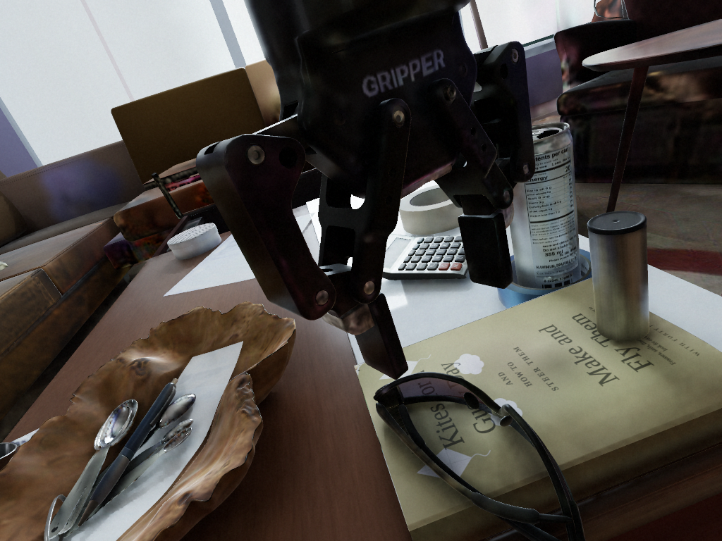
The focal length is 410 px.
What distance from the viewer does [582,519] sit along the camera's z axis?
20.4cm

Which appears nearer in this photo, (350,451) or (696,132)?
(350,451)

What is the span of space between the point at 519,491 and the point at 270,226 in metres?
0.192

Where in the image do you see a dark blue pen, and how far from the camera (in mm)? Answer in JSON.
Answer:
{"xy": [115, 467], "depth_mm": 311}

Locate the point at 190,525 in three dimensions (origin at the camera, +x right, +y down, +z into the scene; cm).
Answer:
(-10.1, 15.2, 24.2)

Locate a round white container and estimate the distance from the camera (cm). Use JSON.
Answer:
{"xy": [215, 239], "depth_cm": 89.9}

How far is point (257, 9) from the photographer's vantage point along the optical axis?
120 millimetres

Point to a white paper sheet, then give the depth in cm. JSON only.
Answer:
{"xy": [233, 265], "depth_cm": 74.7}

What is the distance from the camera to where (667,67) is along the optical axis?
129.5cm

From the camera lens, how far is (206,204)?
1649mm

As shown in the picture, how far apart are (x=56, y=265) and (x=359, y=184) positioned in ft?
5.358

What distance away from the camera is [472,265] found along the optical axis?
0.676 ft

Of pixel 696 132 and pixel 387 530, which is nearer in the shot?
pixel 387 530

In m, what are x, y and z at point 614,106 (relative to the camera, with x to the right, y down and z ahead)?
(0.856, -0.554, 1.374)

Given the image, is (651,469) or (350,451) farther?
(350,451)

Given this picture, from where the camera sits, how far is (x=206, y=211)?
134.6 centimetres

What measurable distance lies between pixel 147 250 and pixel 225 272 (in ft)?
3.863

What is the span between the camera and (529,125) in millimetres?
182

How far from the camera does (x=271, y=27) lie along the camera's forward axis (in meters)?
0.119

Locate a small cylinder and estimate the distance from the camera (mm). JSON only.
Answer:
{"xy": [626, 254], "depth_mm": 243}

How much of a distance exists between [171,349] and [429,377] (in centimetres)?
33.0
